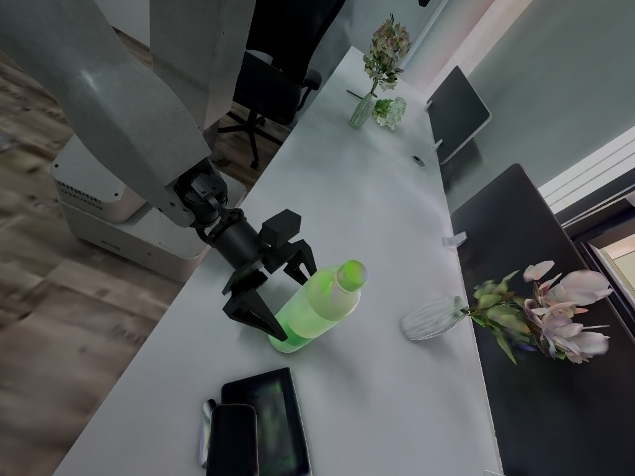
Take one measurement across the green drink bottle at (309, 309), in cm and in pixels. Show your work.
Physical span ≈ 6.0 cm
Opposite edges: (295, 292), (327, 329)
Span in pixels = √((327 − 295)² + (329 − 292)²) = 49 px
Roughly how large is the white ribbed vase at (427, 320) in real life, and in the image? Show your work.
Physical span ≈ 12.9 cm
Opposite edges: (403, 330), (467, 304)
Span in pixels = √((467 − 403)² + (330 − 304)²) = 69 px
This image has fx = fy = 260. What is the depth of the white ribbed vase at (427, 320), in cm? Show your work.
Depth = focal length × physical span ÷ span in pixels = 260 × 12.9 ÷ 69 = 48.6 cm
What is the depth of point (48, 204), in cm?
106.4
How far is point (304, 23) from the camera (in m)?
1.537
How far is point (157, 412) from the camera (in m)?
0.297
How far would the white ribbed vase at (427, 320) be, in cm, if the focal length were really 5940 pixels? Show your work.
Depth = focal length × physical span ÷ span in pixels = 5940 × 12.9 ÷ 69 = 1110.5 cm
